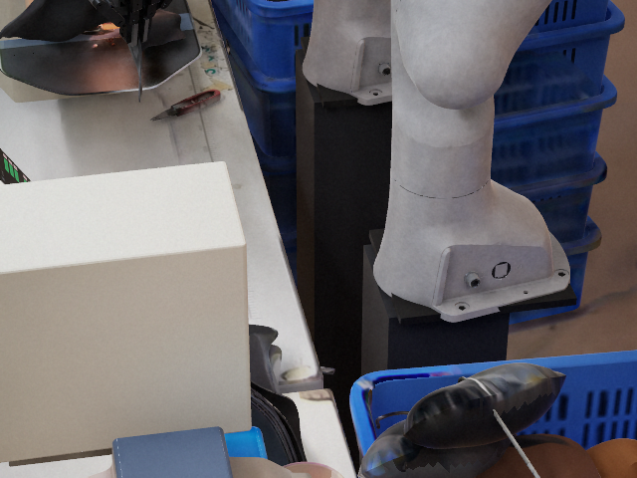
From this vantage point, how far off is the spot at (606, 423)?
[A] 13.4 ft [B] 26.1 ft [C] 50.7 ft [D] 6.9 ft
[D]
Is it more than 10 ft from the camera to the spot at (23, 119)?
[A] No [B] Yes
[A]
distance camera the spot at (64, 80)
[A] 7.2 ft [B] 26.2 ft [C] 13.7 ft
[A]
